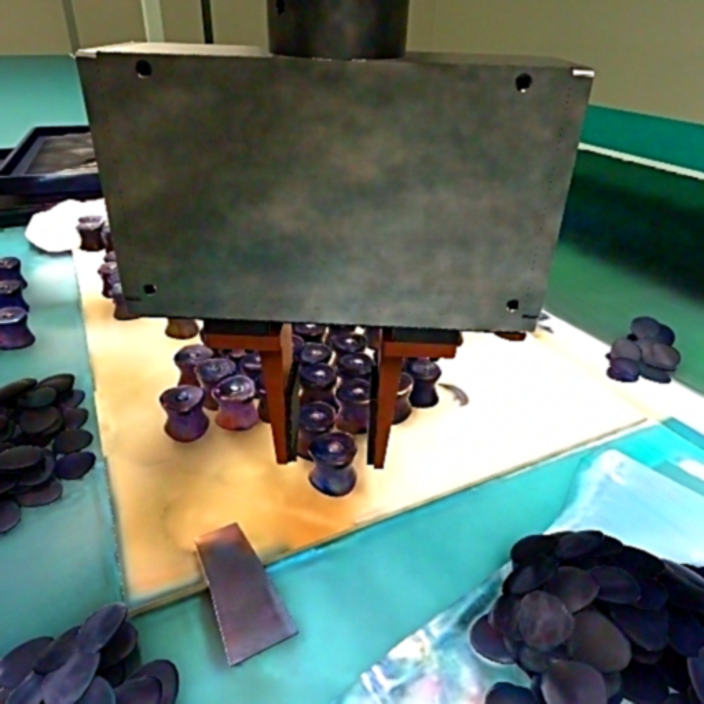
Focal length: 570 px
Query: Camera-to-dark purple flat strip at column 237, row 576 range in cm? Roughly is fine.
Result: 23 centimeters
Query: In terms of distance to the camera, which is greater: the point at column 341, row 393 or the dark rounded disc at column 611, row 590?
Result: the point at column 341, row 393
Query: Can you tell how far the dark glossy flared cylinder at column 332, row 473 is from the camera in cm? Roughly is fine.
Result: 26 centimeters
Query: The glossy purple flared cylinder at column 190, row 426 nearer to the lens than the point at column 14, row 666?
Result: no
